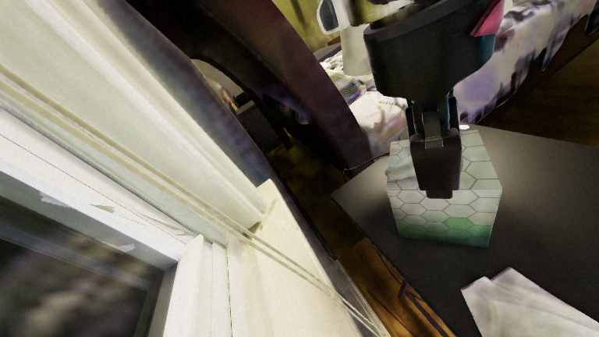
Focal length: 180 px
Check whether the distance from the camera to pixel [518, 226] exceeds 450 millimetres. Answer: no
Is pixel [459, 32] in excess of 70 millimetres from the lens? Answer: yes
Distance of pixel [395, 310] from the lens? Answer: 752 millimetres
How far is pixel [460, 41] away from pixel [228, 326]? Answer: 243 millimetres
What's the range from the camera to pixel [228, 326]? Answer: 137 millimetres
How far is pixel [455, 205] beyond pixel [460, 41] as seen from the camera? Answer: 121 millimetres
Say the depth of pixel [333, 208]. Answer: 1275 millimetres
